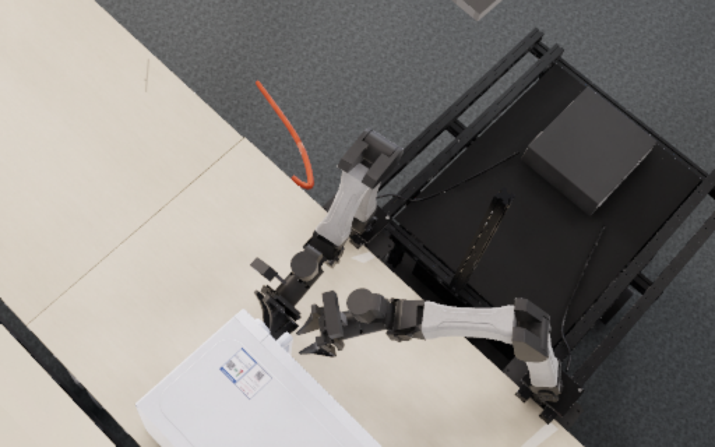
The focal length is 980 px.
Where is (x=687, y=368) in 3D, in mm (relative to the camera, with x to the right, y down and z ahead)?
(1062, 465, 3156)

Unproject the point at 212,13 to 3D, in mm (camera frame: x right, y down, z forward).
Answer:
(-522, -759, 3547)

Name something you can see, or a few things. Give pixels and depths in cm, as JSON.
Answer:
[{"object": "dark grey box", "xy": [588, 137], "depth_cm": 251.1}]

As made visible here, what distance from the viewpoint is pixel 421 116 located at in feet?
11.323

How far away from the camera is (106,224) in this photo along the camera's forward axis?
92.97 inches

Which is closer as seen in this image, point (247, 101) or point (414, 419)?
point (414, 419)

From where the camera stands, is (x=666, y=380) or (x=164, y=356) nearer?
(x=164, y=356)

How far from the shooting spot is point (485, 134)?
2.566 m

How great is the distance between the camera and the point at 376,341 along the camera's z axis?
2.305m

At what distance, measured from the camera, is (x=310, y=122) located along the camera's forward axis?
3399 millimetres

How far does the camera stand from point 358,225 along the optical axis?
2287 mm

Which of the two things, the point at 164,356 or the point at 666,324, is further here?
the point at 666,324

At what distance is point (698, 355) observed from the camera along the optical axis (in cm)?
317.8

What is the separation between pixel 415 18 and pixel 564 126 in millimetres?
1257

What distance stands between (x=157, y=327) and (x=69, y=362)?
20.8 cm

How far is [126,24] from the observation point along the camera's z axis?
11.455 ft

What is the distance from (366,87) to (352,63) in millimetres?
109

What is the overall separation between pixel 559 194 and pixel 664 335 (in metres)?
0.943
